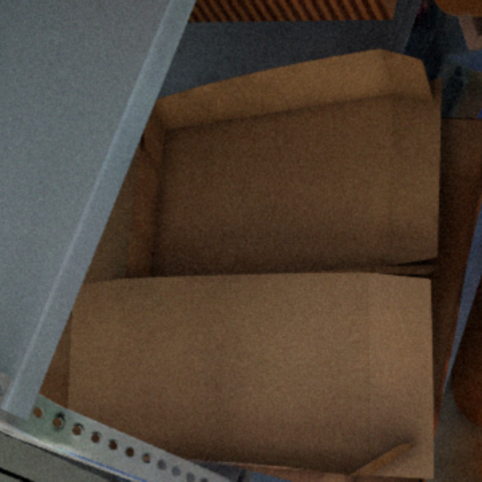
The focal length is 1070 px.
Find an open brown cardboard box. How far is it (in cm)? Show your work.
Pixel: (323, 193)
Edge pixels: (249, 465), (264, 71)
Span in the image = √((264 − 249)² + (465 − 71)²) = 394 px
Real span ≈ 40.2 cm
Distance = focal length × real span / span in the image = 1070 × 40.2 / 394 = 109.2 cm
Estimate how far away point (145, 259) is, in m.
1.140
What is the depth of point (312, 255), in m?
1.067
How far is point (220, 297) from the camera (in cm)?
104.6
